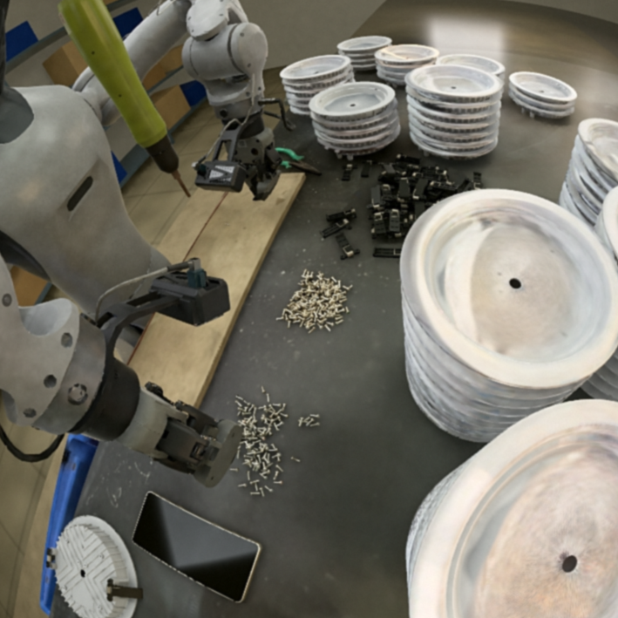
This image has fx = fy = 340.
What's the range from the camera to the black phone at (171, 534)?
[1] 15.1 centimeters [2] 33.0 centimeters
2
In terms of depth, which comes first from the camera: pixel (356, 438) or pixel (220, 396)?
[1] pixel (356, 438) [2] pixel (220, 396)
1
Can you estimate how far pixel (356, 438) is from the black phone at (171, 534)?
[1] 12.0 centimeters [2] 5.6 centimeters [3] 25.7 centimeters
3
